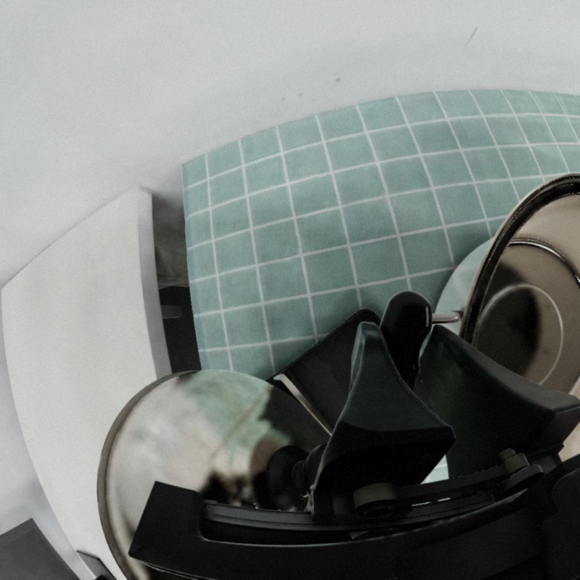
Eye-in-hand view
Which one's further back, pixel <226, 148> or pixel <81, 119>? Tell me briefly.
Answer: It's pixel <226, 148>.
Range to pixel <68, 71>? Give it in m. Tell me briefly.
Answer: I'd say 0.134 m.
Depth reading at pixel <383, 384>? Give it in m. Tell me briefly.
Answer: Around 0.066 m.
